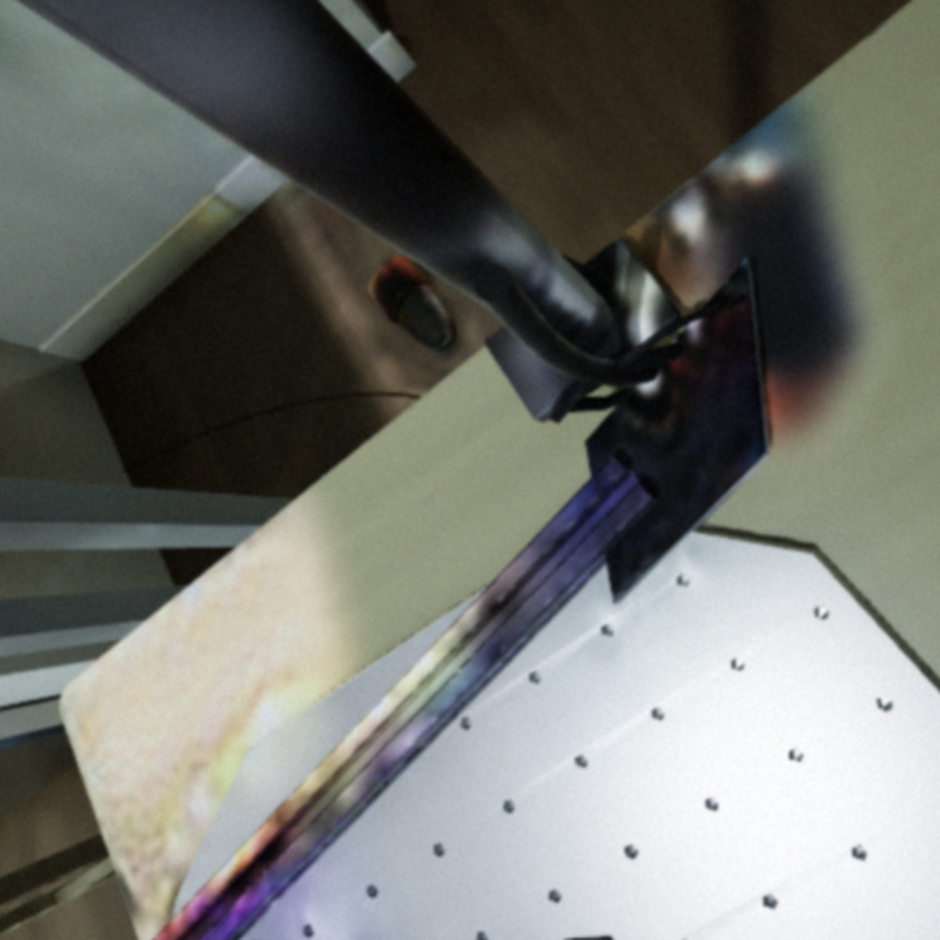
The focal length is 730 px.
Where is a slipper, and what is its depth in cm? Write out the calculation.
Position in the image: (397, 280)
Endpoints: (380, 265), (450, 348)
Apparent span = √((450 − 380)² + (348 − 265)²) = 109 px
True span ≈ 20.5 cm
Distance = focal length × true span ÷ apparent span = 730 × 20.5 ÷ 109 = 137.3 cm
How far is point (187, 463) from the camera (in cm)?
150.1
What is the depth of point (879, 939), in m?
0.271
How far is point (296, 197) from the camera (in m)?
1.517
